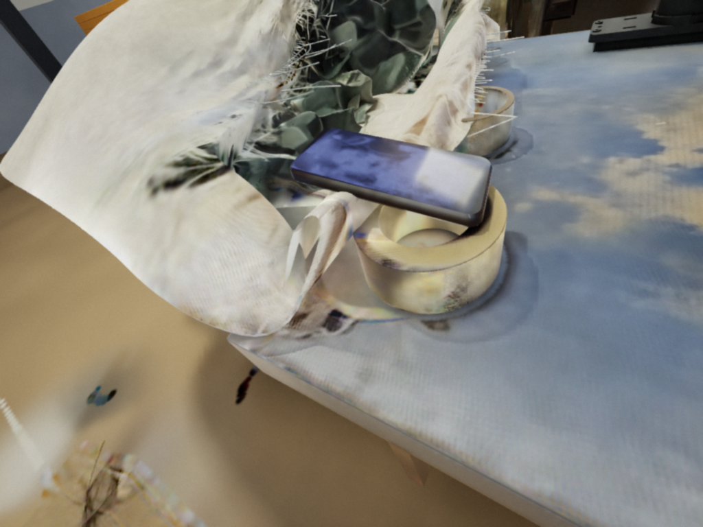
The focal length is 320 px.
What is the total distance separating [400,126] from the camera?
34.7 cm

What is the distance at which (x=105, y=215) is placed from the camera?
302 mm

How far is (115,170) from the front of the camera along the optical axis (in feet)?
1.027

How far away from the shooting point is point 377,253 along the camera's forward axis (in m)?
0.220

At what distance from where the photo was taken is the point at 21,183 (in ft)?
1.410

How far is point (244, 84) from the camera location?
0.417 m

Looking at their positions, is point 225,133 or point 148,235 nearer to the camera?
point 148,235

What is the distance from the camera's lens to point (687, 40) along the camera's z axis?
41.5cm

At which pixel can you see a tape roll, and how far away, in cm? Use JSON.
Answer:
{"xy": [407, 277], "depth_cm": 20.8}

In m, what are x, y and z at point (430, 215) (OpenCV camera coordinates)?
(0.054, -0.033, 0.217)

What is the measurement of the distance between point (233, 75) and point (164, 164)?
219 mm

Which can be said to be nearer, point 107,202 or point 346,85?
point 107,202

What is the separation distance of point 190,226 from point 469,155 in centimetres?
22.6

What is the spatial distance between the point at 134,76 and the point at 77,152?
12.2 cm

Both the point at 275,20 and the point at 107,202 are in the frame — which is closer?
the point at 107,202

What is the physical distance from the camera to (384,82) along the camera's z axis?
541mm

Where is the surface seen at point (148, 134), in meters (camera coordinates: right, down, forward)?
(-0.203, -0.129, 0.317)

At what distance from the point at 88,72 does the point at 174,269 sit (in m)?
0.390

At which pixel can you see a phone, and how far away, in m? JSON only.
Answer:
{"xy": [441, 171], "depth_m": 0.239}
